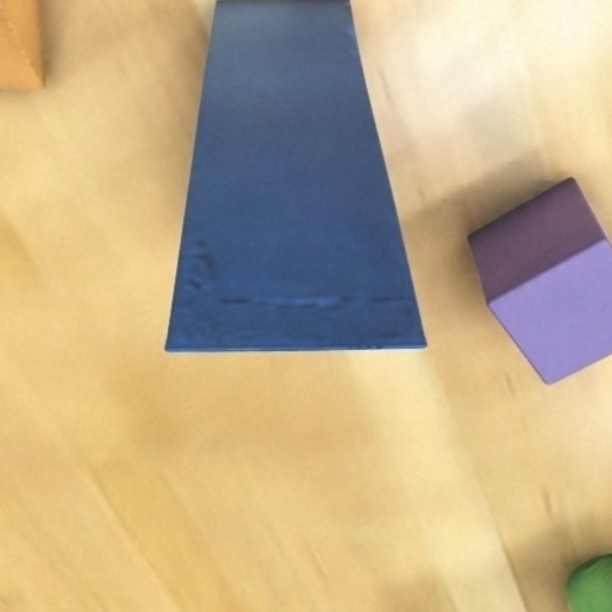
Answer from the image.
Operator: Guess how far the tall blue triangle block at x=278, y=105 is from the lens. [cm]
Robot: about 19.7 centimeters
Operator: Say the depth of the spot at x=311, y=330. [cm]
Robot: about 13.4 centimeters
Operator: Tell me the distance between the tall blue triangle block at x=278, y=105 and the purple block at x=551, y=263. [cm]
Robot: about 10.2 centimeters
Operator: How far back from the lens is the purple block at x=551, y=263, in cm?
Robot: about 26.2 centimeters
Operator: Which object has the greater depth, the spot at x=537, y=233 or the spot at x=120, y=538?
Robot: the spot at x=120, y=538
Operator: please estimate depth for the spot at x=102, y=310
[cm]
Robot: about 31.1 centimeters
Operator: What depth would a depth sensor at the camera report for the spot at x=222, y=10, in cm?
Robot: about 24.6 centimeters
